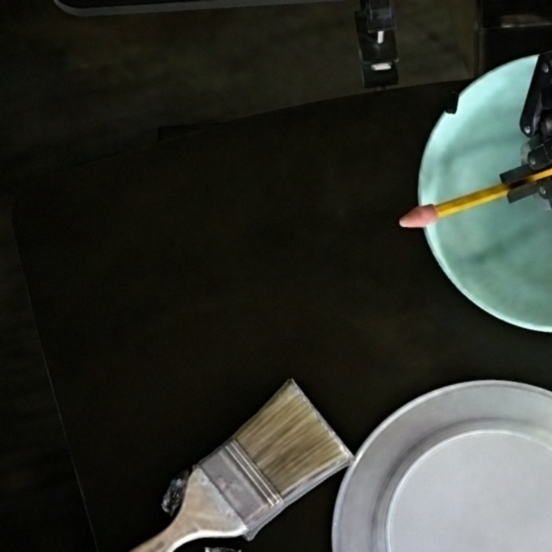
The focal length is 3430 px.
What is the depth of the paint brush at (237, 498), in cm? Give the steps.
Real span ≈ 5.4 cm
Edge pixels: (204, 457), (261, 528)
Span in pixels = √((261 - 204)² + (528 - 457)²) = 91 px
Depth = focal length · real span / span in pixels = 3430 · 5.4 / 91 = 203.5 cm
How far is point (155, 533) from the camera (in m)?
2.050
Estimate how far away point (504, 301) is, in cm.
207.1
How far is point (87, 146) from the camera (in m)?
2.836
